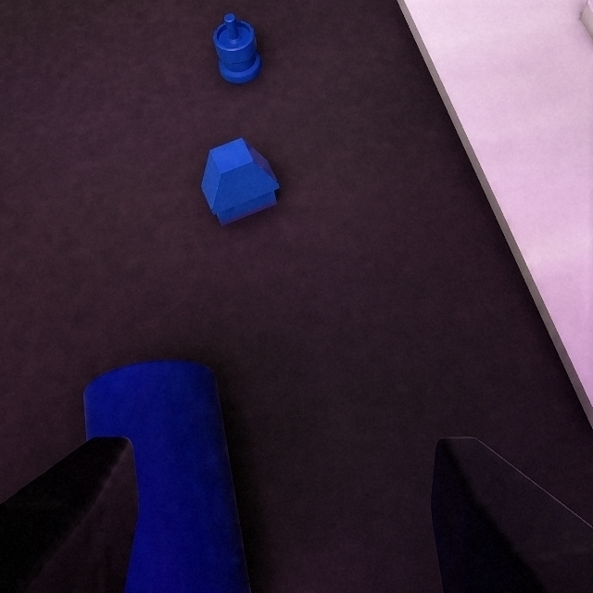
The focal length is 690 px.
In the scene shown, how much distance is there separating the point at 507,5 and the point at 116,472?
0.221 m

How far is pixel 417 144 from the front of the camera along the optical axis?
8.68 inches

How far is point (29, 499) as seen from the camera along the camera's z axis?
0.200 feet

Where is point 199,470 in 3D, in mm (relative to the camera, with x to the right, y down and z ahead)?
(-21, 38, 153)

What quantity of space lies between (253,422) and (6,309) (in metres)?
0.084

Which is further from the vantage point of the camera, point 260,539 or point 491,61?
point 491,61

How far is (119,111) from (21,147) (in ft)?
0.115

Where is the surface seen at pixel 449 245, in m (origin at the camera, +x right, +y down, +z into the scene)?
(0.045, -0.015, 0.204)

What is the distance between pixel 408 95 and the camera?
9.02 inches

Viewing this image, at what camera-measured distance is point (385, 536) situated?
6.70 inches

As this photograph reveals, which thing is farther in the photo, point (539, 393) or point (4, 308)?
point (4, 308)

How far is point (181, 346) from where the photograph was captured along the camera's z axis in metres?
0.197

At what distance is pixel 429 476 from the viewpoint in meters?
0.175

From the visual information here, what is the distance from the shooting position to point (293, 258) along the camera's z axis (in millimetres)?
206

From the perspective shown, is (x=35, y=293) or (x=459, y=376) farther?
(x=35, y=293)

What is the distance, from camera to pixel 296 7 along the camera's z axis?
25.1cm

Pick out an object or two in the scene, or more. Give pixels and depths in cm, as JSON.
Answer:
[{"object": "small blue block", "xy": [233, 188], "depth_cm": 19.8}]

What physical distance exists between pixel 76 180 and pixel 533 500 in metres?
0.198
